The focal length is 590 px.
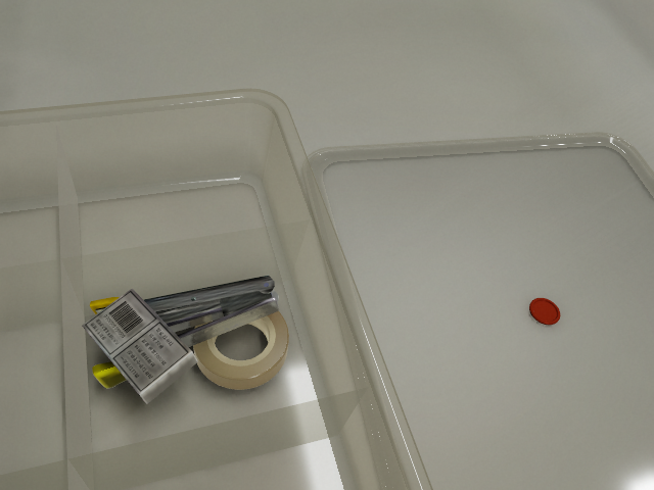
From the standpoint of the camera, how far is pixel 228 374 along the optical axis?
28.6 cm

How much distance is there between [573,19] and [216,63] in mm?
350

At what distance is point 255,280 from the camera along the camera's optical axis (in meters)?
0.30

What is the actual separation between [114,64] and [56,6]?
9.3cm

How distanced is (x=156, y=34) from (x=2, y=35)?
4.50 inches

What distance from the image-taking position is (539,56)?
522mm

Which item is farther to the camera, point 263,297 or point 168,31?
point 168,31

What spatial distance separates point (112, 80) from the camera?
435 mm

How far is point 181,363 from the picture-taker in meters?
0.27

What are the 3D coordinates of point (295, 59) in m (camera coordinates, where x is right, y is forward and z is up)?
(-0.025, 0.477, 0.150)

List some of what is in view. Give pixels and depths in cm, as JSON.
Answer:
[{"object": "staple box", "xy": [165, 359], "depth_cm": 26.4}, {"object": "tape roll", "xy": [260, 366], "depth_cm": 29.1}, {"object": "stapler", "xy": [231, 312], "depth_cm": 29.0}]

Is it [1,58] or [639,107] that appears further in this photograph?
[639,107]

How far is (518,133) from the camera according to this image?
452 mm

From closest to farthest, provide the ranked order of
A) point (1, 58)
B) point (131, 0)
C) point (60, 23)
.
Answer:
point (1, 58) < point (60, 23) < point (131, 0)

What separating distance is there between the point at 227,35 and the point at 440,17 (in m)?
0.20

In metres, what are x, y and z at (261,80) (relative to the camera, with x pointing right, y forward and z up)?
(-0.051, 0.455, 0.127)

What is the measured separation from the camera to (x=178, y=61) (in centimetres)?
45.7

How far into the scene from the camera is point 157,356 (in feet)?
0.87
